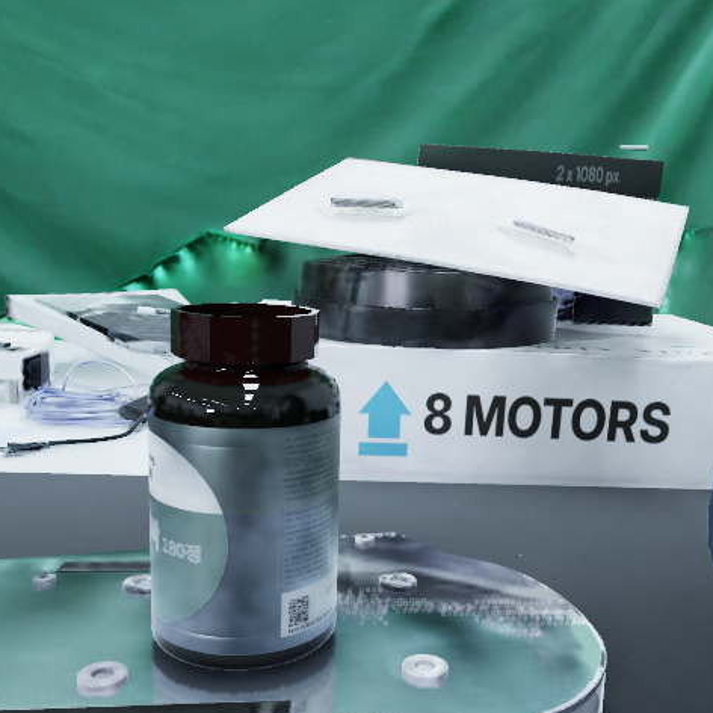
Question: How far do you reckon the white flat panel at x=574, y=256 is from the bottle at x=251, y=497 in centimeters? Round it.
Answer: 37

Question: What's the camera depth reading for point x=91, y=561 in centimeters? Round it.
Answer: 36

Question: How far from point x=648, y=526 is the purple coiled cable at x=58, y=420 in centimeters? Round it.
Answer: 55

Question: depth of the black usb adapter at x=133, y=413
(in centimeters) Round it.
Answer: 80

